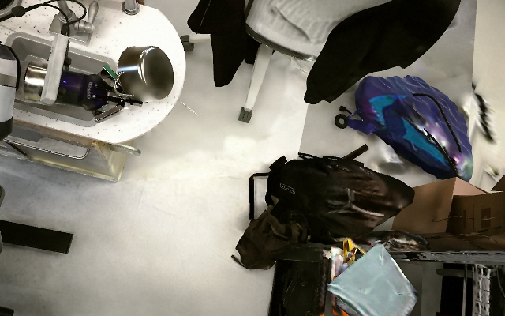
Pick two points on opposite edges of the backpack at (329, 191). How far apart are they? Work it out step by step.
Actual size ~ 30.8 cm
Edges: (325, 155), (337, 243)
Size in pixels = sqrt((337 - 325)**2 + (243 - 155)**2) = 89 px
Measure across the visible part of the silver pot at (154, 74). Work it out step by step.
Actual size ~ 13.0 cm
Edges: (117, 74), (173, 74)
Size in pixels = 173 - 117 = 56 px
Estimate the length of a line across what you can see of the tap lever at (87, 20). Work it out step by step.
Actual size ~ 6.9 cm
Edges: (85, 31), (91, 3)
Size in pixels = sqrt((91 - 85)**2 + (31 - 3)**2) = 29 px
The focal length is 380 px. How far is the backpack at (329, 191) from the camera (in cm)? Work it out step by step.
Distance = focal length * actual size / size in pixels = 380 * 30.8 / 89 = 131.5 cm
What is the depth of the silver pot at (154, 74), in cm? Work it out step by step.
Distance = focal length * actual size / size in pixels = 380 * 13.0 / 56 = 88.2 cm
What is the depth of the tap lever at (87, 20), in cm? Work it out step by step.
Distance = focal length * actual size / size in pixels = 380 * 6.9 / 29 = 90.4 cm
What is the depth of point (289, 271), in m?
1.41
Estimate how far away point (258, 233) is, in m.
1.39
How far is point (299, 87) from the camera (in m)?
1.71
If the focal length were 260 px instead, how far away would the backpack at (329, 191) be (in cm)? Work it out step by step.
Distance = focal length * actual size / size in pixels = 260 * 30.8 / 89 = 90.0 cm
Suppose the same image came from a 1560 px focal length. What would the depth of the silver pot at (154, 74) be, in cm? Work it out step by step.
Distance = focal length * actual size / size in pixels = 1560 * 13.0 / 56 = 362.1 cm
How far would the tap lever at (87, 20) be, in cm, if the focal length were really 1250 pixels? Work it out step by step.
Distance = focal length * actual size / size in pixels = 1250 * 6.9 / 29 = 297.4 cm
